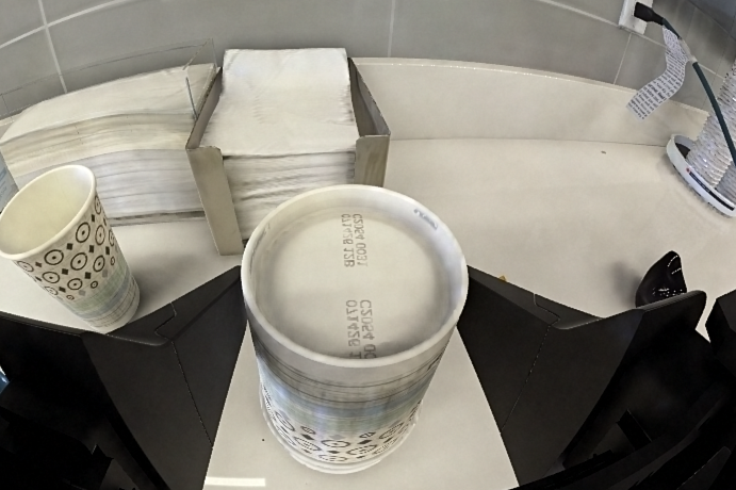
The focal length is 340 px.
<question>alignment move for the napkin holder seen at (202, 163)?
(a) 9.0 cm to the right / 1.8 cm up
(b) 9.0 cm to the left / 1.8 cm up</question>
<answer>b</answer>
<question>Give me the side offset to the upright paper cup seen at (56, 210), measured from the fingertips.
(a) 21.9 cm to the left
(b) 21.9 cm to the right</question>
<answer>a</answer>
<question>How far in front of the tool tip does the napkin holder seen at (202, 163) sit along the tool axis, ignoring sideways offset?
(a) 7.1 cm
(b) 2.4 cm
(c) 12.4 cm
(d) 4.1 cm</question>
<answer>c</answer>
<question>What is the remaining forward travel for the fingers to reach the upright paper cup seen at (56, 210)?
(a) 10.7 cm
(b) 19.8 cm</question>
<answer>a</answer>
